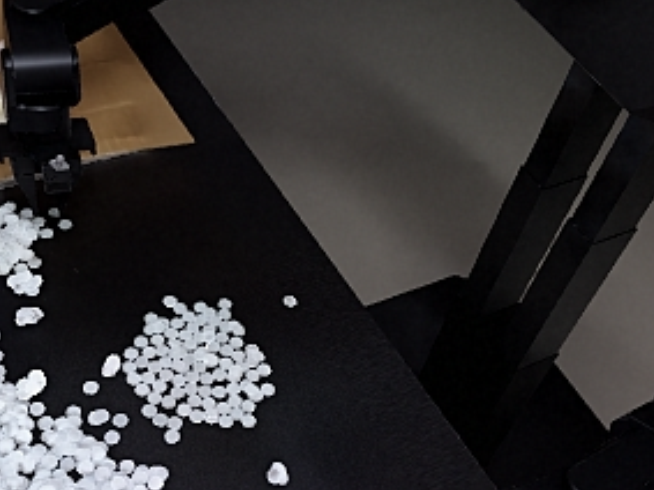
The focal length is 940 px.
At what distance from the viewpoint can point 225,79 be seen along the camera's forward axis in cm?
251.2

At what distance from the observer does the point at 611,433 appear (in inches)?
35.97

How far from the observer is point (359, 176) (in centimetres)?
236.2

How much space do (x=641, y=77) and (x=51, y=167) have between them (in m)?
0.559

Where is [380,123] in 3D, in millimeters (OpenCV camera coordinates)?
(140, -324, 2510)

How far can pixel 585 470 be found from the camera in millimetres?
795

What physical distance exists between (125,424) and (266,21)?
6.305ft

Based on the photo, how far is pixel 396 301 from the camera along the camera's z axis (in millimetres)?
1795

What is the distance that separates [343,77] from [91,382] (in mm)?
1744

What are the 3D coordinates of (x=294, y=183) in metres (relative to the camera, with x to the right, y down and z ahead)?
(-0.081, -0.151, 2.305)

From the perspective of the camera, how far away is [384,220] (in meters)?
2.279

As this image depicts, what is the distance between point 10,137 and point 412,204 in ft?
4.756

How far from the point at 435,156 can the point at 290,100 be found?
0.414 metres

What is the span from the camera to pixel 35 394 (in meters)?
0.976

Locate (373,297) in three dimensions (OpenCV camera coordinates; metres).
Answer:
(0.103, 0.117, 2.117)

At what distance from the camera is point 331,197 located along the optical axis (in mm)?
2297

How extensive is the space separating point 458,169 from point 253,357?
1.487m

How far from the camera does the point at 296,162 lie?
2354 millimetres
